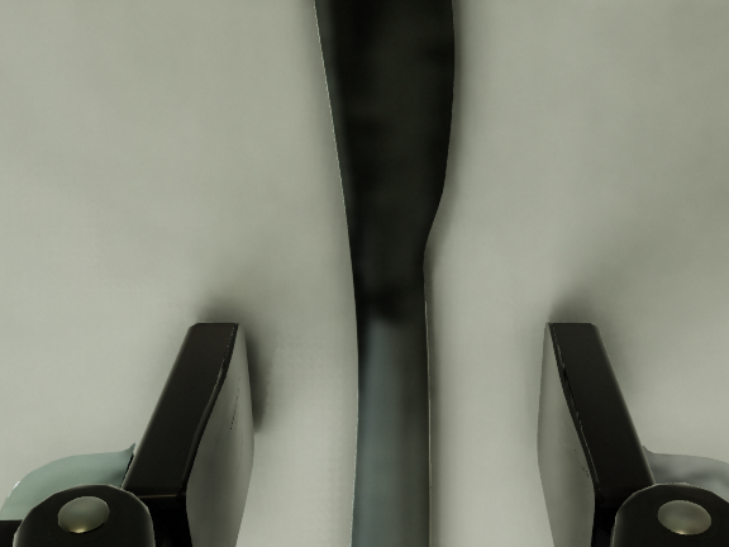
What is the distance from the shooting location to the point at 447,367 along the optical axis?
13.7cm

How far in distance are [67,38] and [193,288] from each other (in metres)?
0.034

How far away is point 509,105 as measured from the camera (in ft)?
0.392

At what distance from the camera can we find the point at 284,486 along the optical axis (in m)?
0.148

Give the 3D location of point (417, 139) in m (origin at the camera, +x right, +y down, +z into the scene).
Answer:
(0.006, -0.015, 0.118)

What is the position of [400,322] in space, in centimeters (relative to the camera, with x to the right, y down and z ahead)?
(0.4, 0.6, 12.9)

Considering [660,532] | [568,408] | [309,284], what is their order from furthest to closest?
[309,284] > [568,408] > [660,532]

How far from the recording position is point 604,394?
0.114 metres

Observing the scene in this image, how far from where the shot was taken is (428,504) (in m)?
0.144

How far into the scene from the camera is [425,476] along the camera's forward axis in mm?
141

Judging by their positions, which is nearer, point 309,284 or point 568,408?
point 568,408

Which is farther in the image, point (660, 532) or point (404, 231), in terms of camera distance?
point (404, 231)

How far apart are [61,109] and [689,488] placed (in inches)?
3.17

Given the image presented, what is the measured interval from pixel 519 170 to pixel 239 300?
0.039 metres

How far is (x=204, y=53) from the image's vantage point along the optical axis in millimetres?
118

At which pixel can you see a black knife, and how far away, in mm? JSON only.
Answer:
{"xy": [372, 58], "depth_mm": 114}

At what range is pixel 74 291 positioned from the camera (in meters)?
0.134
